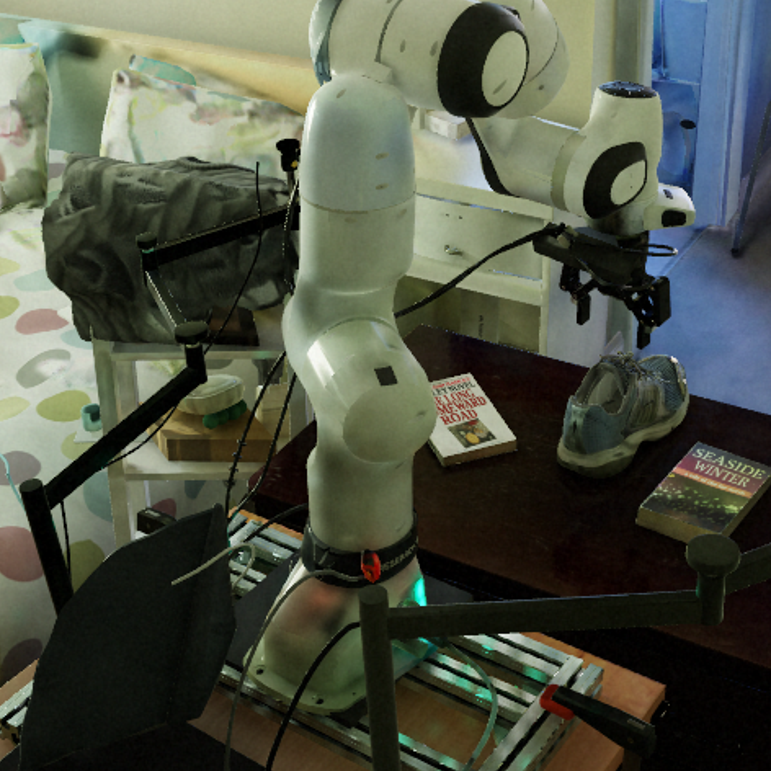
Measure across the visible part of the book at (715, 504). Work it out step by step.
Actual size ~ 11.3 cm
Edges: (672, 470), (739, 524)
Apparent size = sqrt((739 - 672)**2 + (524 - 470)**2) = 86 px
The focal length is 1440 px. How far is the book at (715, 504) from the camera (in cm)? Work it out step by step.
Distance = focal length * actual size / apparent size = 1440 * 11.3 / 86 = 189.2 cm
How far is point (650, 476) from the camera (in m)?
1.89
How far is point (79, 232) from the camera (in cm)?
207.8
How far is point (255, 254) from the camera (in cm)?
202.2
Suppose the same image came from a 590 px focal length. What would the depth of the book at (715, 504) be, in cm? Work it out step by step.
Distance = focal length * actual size / apparent size = 590 * 11.3 / 86 = 77.5 cm
